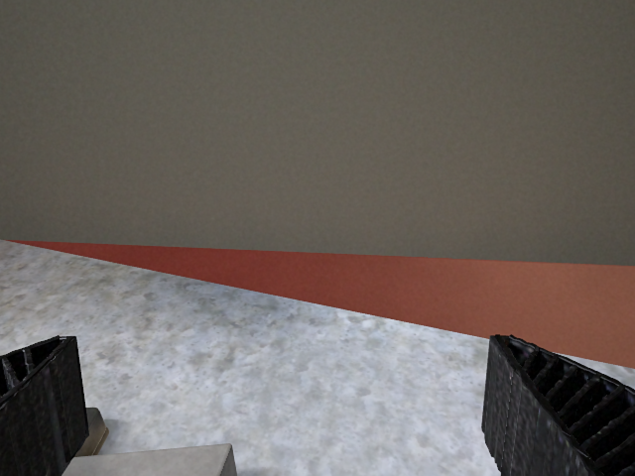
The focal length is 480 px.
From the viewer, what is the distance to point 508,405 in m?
0.093

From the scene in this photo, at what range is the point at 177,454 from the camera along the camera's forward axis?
11.36 inches

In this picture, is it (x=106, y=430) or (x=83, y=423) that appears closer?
(x=83, y=423)

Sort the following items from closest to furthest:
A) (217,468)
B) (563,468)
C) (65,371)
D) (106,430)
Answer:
1. (563,468)
2. (65,371)
3. (217,468)
4. (106,430)

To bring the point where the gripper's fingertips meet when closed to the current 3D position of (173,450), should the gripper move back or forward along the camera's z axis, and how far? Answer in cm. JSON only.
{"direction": "forward", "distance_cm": 17.1}

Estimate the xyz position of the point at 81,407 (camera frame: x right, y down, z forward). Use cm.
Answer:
(-5.3, 3.8, 10.8)

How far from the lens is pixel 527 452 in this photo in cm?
8.5

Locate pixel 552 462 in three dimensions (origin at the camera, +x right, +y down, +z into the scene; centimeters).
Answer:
(3.8, 3.6, 7.7)

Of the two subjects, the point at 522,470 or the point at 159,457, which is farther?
the point at 159,457

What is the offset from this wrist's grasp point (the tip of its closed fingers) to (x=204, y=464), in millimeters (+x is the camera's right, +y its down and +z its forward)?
(-59, 105, 164)

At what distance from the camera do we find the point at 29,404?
0.088 metres

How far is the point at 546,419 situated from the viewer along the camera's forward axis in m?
0.078

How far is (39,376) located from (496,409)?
0.298 feet

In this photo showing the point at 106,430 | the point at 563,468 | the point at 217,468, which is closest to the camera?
the point at 563,468

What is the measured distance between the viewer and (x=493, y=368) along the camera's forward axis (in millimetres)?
100

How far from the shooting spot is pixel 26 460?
0.287 feet

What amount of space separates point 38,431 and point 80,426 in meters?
0.018

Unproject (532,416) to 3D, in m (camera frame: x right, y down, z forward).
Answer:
(0.037, 0.031, 0.083)

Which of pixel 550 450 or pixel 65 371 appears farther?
pixel 65 371

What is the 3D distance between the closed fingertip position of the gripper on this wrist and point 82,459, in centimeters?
23.7

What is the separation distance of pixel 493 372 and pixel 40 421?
91 millimetres

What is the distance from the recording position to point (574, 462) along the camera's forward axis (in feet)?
0.230

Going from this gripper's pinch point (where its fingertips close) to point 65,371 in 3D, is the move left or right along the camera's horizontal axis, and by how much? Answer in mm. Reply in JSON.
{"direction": "left", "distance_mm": 45}

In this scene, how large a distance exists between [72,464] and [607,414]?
0.982ft

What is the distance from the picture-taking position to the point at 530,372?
93mm

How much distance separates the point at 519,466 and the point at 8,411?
0.301 feet

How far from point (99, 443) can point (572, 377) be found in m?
0.354
